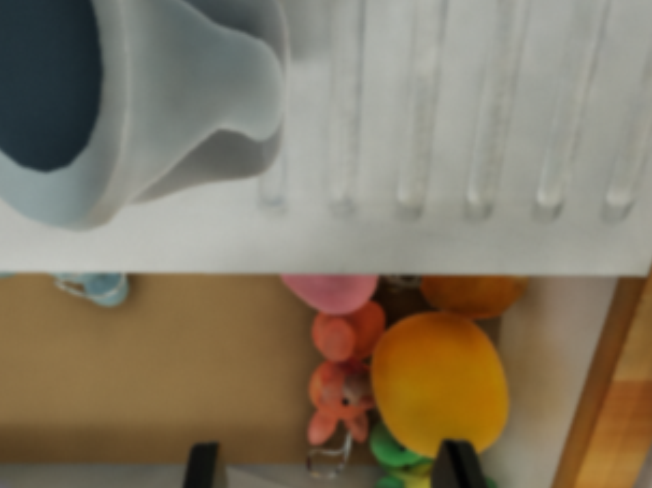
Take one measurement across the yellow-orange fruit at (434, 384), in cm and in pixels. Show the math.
Actual size ≈ 5.4 cm
Edges: (374, 390), (505, 377)
Size in the image = sqrt((505 - 374)^2 + (390 - 377)^2) = 132 px
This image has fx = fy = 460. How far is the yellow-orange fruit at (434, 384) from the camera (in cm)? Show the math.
Distance = focal length * actual size / size in the image = 460 * 5.4 / 132 = 18.8 cm
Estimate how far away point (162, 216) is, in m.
0.12
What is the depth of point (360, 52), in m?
0.11
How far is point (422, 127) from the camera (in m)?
0.12
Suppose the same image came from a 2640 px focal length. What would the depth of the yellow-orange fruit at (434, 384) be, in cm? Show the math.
Distance = focal length * actual size / size in the image = 2640 * 5.4 / 132 = 108.0 cm
